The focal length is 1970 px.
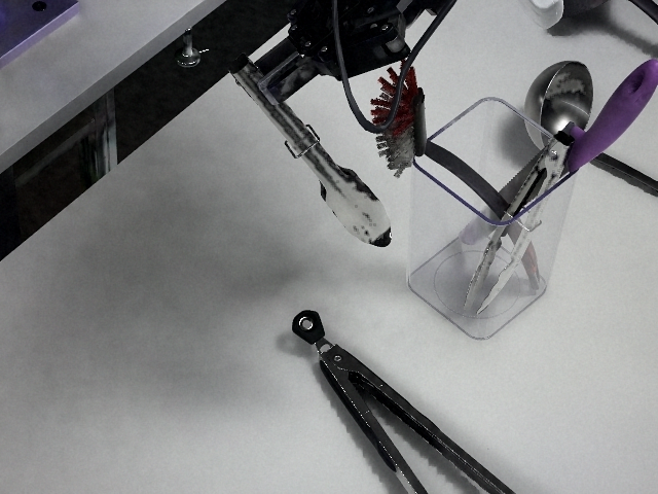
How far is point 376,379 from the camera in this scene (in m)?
1.61

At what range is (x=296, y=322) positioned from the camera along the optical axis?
5.352 feet

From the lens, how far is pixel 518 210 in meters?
1.61

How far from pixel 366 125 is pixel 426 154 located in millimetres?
276

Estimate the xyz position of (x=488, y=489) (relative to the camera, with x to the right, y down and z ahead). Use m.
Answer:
(0.127, 0.192, 1.558)

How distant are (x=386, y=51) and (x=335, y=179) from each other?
0.12 meters

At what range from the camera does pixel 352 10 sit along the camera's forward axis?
1.35 m

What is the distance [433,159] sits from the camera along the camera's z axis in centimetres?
157.7

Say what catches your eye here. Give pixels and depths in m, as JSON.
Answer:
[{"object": "purple handled utensil", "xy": [618, 112], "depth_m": 1.488}, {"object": "kitchen utensil", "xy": [413, 139], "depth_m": 1.554}]

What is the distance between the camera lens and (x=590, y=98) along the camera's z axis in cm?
181.0

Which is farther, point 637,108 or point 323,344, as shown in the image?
point 323,344

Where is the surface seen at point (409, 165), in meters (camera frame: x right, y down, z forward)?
(0.064, -0.065, 1.565)

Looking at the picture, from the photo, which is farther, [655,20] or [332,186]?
[655,20]

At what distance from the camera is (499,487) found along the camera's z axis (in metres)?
1.54

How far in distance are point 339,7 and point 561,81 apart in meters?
0.49

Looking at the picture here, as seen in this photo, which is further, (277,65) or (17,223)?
(17,223)

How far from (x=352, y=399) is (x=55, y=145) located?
695 millimetres

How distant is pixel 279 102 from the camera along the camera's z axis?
53.83 inches
